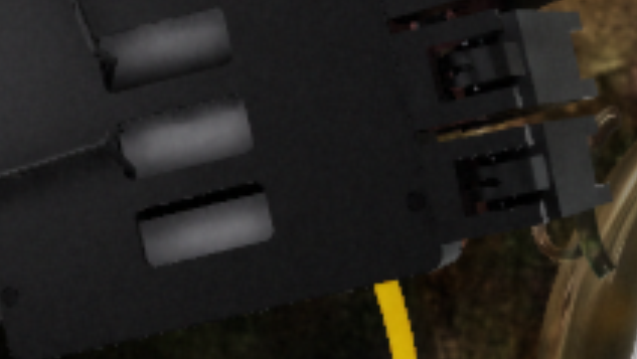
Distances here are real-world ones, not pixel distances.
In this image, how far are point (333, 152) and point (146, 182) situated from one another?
56 mm

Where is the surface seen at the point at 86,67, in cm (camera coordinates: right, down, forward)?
(-6.7, -3.2, 50.9)

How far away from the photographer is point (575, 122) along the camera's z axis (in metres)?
0.527

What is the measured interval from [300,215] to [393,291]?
830mm

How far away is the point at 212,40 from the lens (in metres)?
0.506

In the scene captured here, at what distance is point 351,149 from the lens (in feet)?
1.612

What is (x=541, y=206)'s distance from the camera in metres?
0.481

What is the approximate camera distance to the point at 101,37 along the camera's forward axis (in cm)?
50.9

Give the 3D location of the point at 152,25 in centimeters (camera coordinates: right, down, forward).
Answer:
(-4.8, -4.5, 50.9)

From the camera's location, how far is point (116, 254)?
0.508m

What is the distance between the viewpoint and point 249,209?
0.509m

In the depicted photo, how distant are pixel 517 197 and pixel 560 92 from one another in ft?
0.144

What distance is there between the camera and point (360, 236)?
49.2 centimetres
